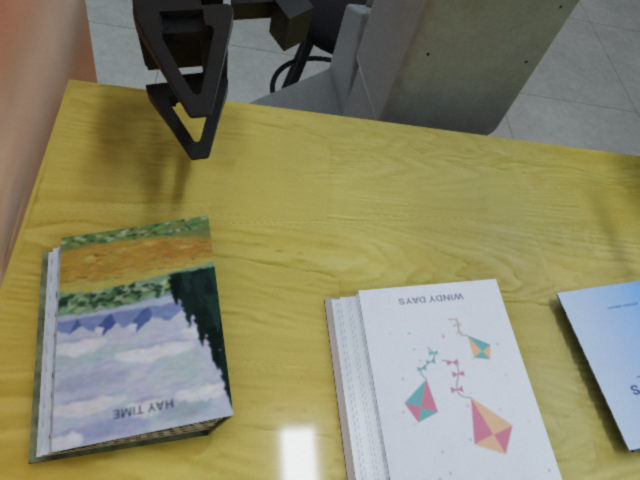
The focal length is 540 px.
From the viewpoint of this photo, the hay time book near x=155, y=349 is 401mm away.
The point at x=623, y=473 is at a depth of 463mm.
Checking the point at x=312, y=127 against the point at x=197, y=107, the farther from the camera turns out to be the point at x=312, y=127.
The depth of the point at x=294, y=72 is 1351mm.
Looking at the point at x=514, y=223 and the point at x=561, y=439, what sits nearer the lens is the point at x=561, y=439.
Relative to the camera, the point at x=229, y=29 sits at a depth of 381mm.
